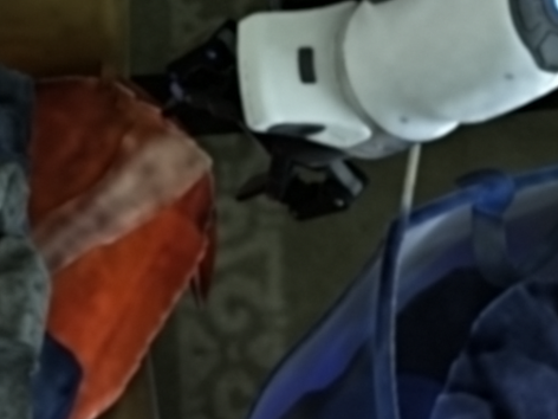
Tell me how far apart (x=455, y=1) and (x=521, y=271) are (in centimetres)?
49.1

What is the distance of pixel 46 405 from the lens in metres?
1.13

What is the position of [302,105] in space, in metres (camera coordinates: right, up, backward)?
(0.013, 0.057, -0.965)

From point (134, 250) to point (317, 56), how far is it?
0.38m

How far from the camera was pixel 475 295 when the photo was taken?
54.15 inches

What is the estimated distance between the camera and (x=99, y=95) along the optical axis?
1.34m

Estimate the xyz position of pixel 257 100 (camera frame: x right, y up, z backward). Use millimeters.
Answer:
(-12, 61, -960)

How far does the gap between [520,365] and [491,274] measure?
3.99 inches

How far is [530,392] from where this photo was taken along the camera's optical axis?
124.1cm

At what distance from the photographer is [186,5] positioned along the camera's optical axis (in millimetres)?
1951

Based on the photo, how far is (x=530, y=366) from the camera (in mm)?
1255

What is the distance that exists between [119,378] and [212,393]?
491 mm

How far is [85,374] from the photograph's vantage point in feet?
4.09

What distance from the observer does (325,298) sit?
5.933ft

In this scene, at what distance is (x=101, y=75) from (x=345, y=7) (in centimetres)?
40.3

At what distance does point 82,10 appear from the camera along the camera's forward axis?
4.257ft

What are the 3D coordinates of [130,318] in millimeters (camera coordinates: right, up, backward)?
(-110, -82, -1289)
